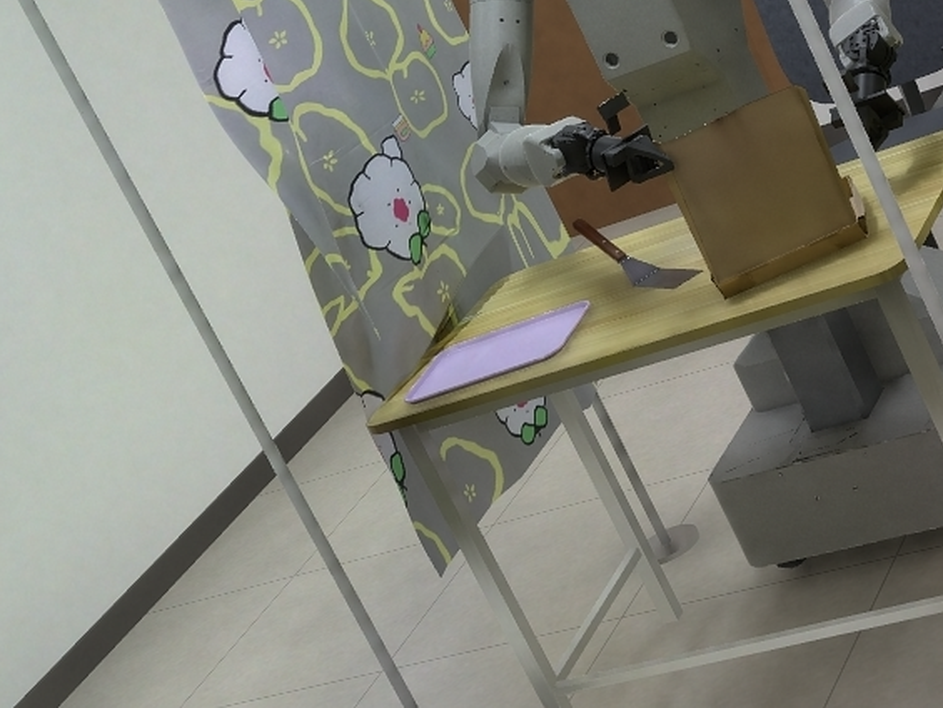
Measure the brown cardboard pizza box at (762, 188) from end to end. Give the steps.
Real size ~ 26.0 cm
Opposite edges: (730, 112), (797, 267)
Size in pixels = sqrt((797 - 730)**2 + (267 - 112)**2) = 169 px
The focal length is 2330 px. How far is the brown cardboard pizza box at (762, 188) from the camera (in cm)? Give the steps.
Distance = focal length * real size / size in pixels = 2330 * 26.0 / 169 = 358.5 cm
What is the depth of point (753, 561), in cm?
435.8
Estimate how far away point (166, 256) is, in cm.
368.5
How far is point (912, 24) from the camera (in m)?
4.95
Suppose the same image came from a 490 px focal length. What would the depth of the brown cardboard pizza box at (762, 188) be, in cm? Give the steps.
Distance = focal length * real size / size in pixels = 490 * 26.0 / 169 = 75.4 cm
